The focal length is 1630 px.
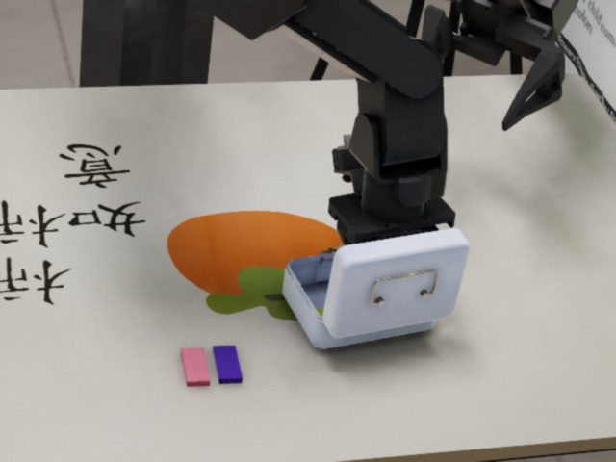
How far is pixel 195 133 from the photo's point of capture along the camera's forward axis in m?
1.76

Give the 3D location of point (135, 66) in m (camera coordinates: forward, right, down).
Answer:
(1.900, -0.201, -0.191)

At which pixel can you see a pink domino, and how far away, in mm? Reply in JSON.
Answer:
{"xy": [193, 378], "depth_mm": 1435}

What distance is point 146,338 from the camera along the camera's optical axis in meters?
1.48

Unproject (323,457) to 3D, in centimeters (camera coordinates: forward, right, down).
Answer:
(138.5, 1.4, 19.3)

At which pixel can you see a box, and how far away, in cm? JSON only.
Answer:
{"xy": [357, 283], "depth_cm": 141.6}

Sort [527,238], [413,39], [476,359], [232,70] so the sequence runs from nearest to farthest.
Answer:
[413,39], [476,359], [527,238], [232,70]

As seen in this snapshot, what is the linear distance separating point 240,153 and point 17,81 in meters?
1.52

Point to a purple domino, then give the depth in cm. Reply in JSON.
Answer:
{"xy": [225, 361], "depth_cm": 145.8}

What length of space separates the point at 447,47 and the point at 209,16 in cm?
41.7

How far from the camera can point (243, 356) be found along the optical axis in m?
1.48

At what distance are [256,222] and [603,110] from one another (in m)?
0.49

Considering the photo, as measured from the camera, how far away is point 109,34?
6.158 feet

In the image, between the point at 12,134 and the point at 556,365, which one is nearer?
the point at 556,365

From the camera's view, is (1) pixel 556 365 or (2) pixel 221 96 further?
(2) pixel 221 96

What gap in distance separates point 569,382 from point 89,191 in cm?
51.8

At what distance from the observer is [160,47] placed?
197.6 centimetres

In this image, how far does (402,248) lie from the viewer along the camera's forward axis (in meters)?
1.42

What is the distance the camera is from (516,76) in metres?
1.94

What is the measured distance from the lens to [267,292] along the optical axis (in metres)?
1.55
